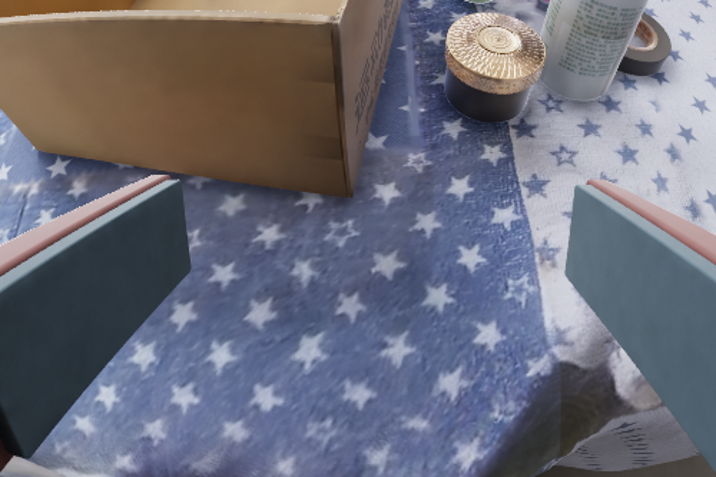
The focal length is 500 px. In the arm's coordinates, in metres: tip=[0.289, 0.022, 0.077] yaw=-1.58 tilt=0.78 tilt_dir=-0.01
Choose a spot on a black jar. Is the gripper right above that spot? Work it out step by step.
Black jar: at (468, 99)
Where the gripper would land: (383, 337)
Offset right in the image ~ 0.043 m
Offset up in the image ~ 0.118 m
Image right, in the arm's axes = (cos(yaw), sin(yaw)) = (cos(-1.58), sin(-1.58)) = (-0.009, -1.000)
Image up, in the arm's axes = (-sin(yaw), cos(yaw)) = (1.000, -0.009)
Move = offset right * image right + offset up * image up = 0.043 * (-0.009, -1.000) + 0.118 * (1.000, -0.009) = (0.118, -0.044) m
Target = tip + move = (0.289, 0.022) + (0.118, -0.044) = (0.407, -0.022) m
Length of the move = sqrt(0.118**2 + (-0.044)**2) = 0.126 m
Lined up (within 0.02 m)? 0.126 >= 0.02, so no
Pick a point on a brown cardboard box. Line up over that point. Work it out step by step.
Brown cardboard box: at (188, 62)
Where the gripper would land: (383, 337)
Offset right in the image ~ -0.072 m
Offset up in the image ~ 0.075 m
Image right, in the arm's axes = (cos(yaw), sin(yaw)) = (cos(-1.58), sin(-1.58)) = (-0.009, -1.000)
Image up, in the arm's axes = (-sin(yaw), cos(yaw)) = (1.000, -0.009)
Move = offset right * image right + offset up * image up = -0.072 * (-0.009, -1.000) + 0.075 * (1.000, -0.009) = (0.076, 0.071) m
Target = tip + move = (0.289, 0.022) + (0.076, 0.071) = (0.365, 0.093) m
Length of the move = sqrt(0.076**2 + 0.071**2) = 0.104 m
Already lined up (within 0.02 m)? 0.104 >= 0.02, so no
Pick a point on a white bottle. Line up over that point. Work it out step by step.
White bottle: at (584, 22)
Where the gripper would land: (383, 337)
Offset right in the image ~ 0.098 m
Offset up in the image ~ 0.138 m
Image right, in the arm's axes = (cos(yaw), sin(yaw)) = (cos(-1.58), sin(-1.58)) = (-0.009, -1.000)
Image up, in the arm's axes = (-sin(yaw), cos(yaw)) = (1.000, -0.009)
Move = offset right * image right + offset up * image up = 0.098 * (-0.009, -1.000) + 0.138 * (1.000, -0.009) = (0.137, -0.099) m
Target = tip + move = (0.289, 0.022) + (0.137, -0.099) = (0.426, -0.077) m
Length of the move = sqrt(0.137**2 + (-0.099)**2) = 0.169 m
Already lined up (within 0.02 m)? 0.169 >= 0.02, so no
